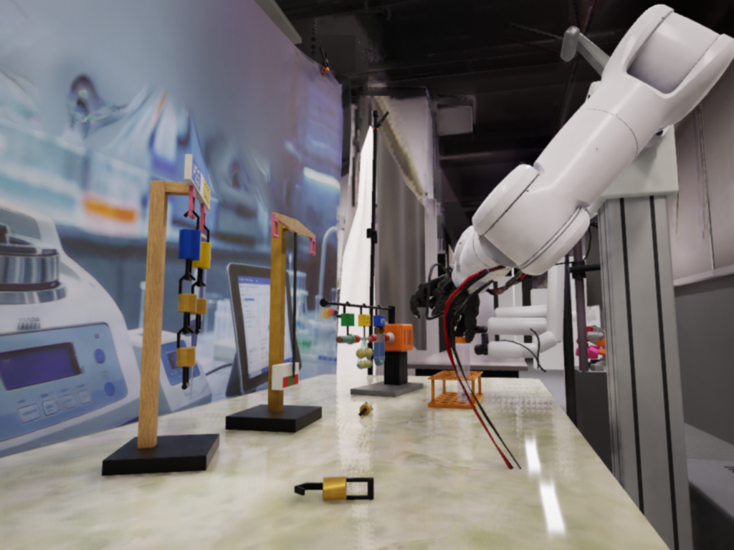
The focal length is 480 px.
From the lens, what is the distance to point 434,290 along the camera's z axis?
1409 mm

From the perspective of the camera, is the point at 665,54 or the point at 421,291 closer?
the point at 665,54

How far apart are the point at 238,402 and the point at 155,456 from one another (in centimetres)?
53.2

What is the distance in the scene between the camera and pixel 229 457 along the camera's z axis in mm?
607

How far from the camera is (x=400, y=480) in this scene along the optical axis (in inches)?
20.19

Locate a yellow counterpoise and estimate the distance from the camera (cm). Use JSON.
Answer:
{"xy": [206, 251], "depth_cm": 66.3}

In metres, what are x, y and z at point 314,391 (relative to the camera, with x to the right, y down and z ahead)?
(-0.138, 0.306, 1.264)

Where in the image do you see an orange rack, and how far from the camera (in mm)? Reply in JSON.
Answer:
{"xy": [436, 402], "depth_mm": 1019}

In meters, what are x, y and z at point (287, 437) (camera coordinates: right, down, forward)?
(-0.119, 0.244, 0.724)

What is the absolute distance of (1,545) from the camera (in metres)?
0.361

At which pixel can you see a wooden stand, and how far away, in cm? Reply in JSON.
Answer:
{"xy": [289, 421], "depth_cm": 74.9}

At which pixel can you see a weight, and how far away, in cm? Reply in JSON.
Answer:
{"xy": [336, 490], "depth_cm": 44.6}

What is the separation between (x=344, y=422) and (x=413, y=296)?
0.624 metres

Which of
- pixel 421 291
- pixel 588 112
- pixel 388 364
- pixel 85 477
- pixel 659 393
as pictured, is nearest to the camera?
pixel 85 477

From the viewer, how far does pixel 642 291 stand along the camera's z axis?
77.4 centimetres

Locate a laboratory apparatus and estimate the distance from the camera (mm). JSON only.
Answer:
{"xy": [396, 356], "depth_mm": 1272}

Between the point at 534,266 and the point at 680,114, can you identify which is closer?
the point at 534,266

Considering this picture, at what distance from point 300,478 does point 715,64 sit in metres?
0.677

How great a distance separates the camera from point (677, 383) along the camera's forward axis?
747 mm

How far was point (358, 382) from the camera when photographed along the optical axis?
1.468 meters

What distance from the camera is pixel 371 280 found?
2.264 metres

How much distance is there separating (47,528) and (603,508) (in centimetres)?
47.5
